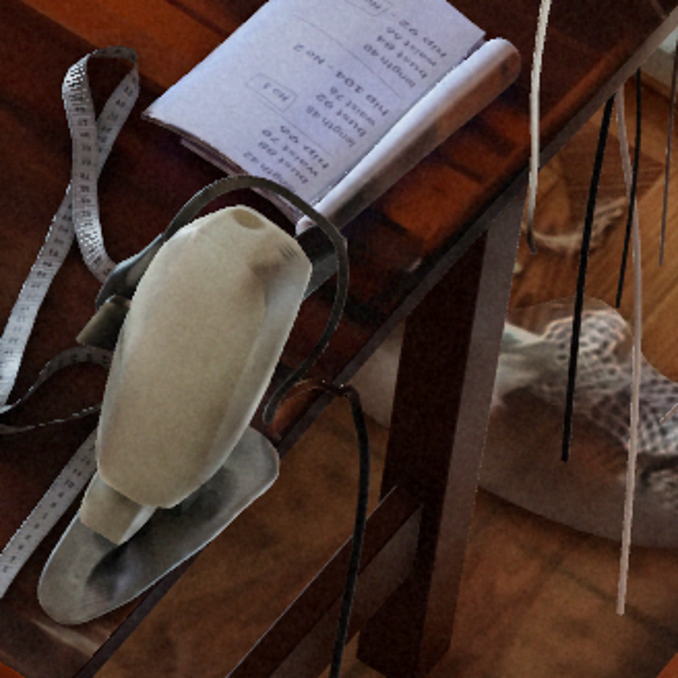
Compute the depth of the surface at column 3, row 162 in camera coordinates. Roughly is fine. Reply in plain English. Measured from the camera, the surface at column 3, row 162 is 399 centimetres away.
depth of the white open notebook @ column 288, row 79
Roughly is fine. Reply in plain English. The range from the camera to the white open notebook @ column 288, row 79 is 401 centimetres.
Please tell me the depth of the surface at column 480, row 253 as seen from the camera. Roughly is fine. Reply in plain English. From where the picture was taken, the surface at column 480, row 253 is about 430 centimetres away.
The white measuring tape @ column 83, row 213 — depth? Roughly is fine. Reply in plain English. The estimated depth of the white measuring tape @ column 83, row 213 from the camera is 396 centimetres.
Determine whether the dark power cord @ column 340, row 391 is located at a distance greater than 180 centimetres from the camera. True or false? True
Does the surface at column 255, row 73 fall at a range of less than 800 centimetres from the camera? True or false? True
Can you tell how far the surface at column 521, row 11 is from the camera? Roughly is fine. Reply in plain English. The surface at column 521, row 11 is at a depth of 410 centimetres.
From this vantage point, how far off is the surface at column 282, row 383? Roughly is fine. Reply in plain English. The distance between the lens and the surface at column 282, row 383 is 390 centimetres.
